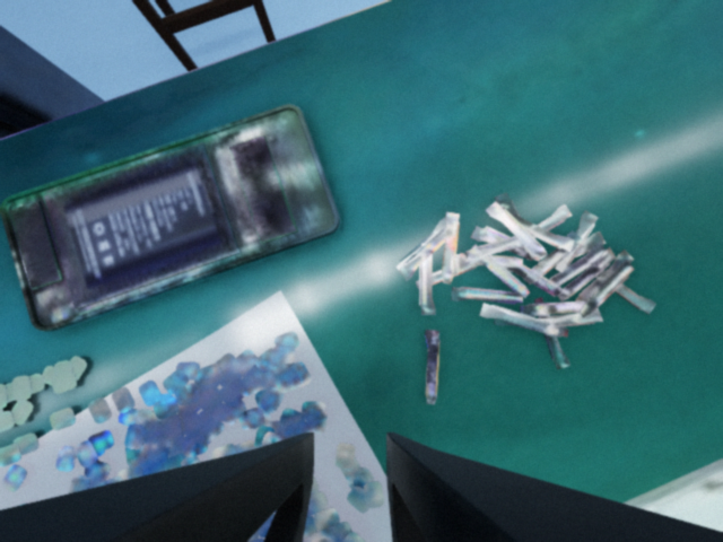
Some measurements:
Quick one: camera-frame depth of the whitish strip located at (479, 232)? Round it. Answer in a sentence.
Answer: The whitish strip located at (479, 232) appears at a camera distance of 13 cm.
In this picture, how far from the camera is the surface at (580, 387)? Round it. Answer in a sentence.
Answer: The surface at (580, 387) has a depth from the camera of 13 cm.
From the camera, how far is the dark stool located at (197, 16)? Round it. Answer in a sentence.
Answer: The depth of the dark stool located at (197, 16) is 75 cm.
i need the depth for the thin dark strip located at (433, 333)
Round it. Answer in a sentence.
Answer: The camera sees the thin dark strip located at (433, 333) at a depth of 13 cm.
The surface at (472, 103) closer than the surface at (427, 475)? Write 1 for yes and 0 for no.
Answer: 0
